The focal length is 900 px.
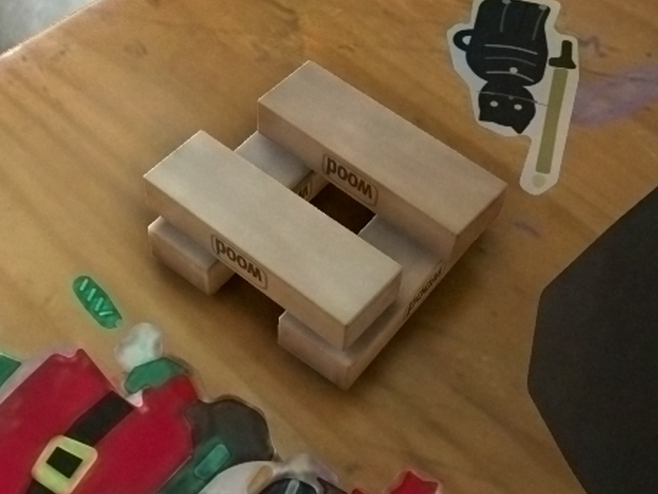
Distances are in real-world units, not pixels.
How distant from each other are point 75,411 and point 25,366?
0.070ft

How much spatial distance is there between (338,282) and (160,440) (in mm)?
65

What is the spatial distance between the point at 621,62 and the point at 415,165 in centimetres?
11.5

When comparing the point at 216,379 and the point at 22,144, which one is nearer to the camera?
the point at 216,379

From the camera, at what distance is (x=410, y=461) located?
241 mm

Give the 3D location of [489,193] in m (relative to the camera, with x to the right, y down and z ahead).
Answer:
(0.044, -0.015, 0.257)

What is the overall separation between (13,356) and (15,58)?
0.125 m

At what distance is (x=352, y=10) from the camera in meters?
0.345

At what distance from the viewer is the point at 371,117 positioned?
0.272 metres

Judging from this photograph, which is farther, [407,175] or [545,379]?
[407,175]

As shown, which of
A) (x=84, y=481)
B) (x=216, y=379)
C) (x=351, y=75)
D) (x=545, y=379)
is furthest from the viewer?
(x=351, y=75)

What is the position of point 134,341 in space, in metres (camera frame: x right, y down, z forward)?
(-0.056, 0.027, 0.257)

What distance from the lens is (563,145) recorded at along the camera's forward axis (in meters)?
0.310

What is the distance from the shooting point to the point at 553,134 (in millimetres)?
313

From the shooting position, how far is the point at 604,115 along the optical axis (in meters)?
0.319

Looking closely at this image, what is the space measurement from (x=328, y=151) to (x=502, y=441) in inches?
3.74

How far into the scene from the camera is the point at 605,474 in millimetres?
77

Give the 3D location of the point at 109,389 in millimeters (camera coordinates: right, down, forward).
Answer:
(-61, 40, 247)

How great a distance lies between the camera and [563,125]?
0.315 metres

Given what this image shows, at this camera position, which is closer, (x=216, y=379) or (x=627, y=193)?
(x=216, y=379)

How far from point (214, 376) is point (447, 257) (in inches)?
2.91

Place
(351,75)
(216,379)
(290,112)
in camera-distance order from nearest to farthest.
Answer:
(216,379), (290,112), (351,75)

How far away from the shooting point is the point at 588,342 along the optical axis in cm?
8.1
